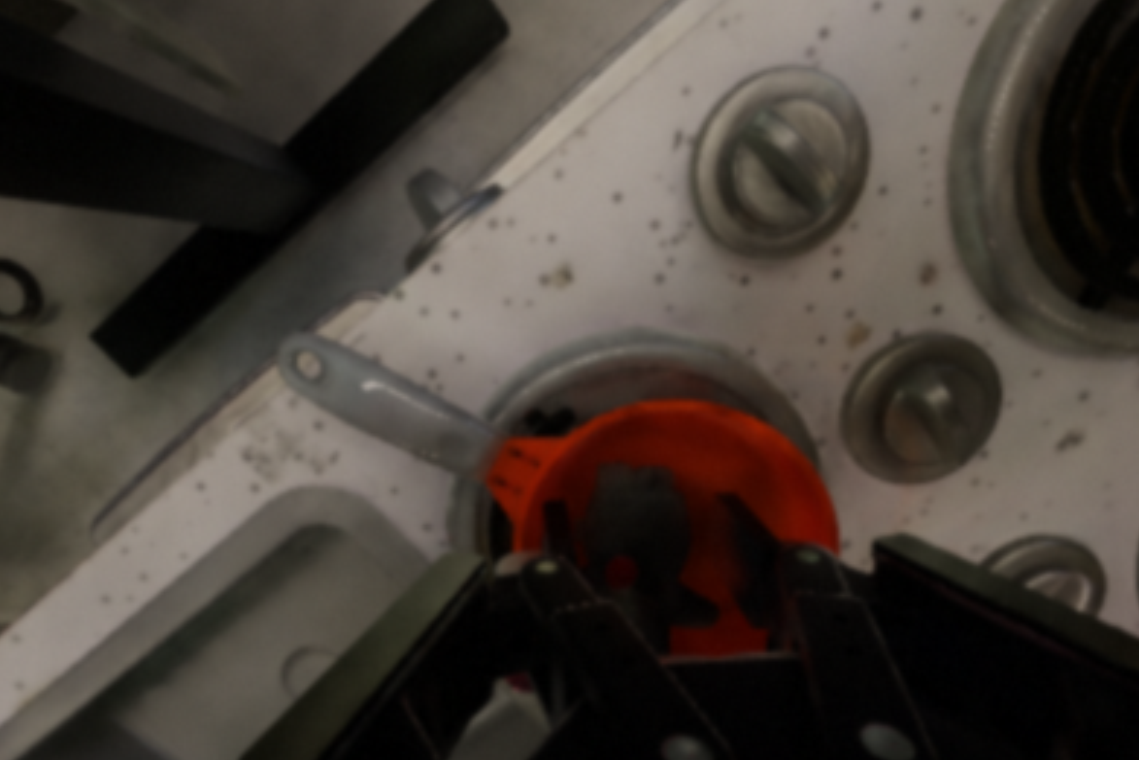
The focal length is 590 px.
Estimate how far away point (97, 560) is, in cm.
21.8
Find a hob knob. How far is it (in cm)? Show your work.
Location: (924, 397)
Opposite edges: (877, 413), (987, 413)
Size in pixels = 987 - 877 = 110 px
True size ≈ 3.5 cm
Distance = focal length × true size / size in pixels = 590 × 3.5 / 110 = 18.8 cm
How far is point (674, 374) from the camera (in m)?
0.192
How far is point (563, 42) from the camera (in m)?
0.650
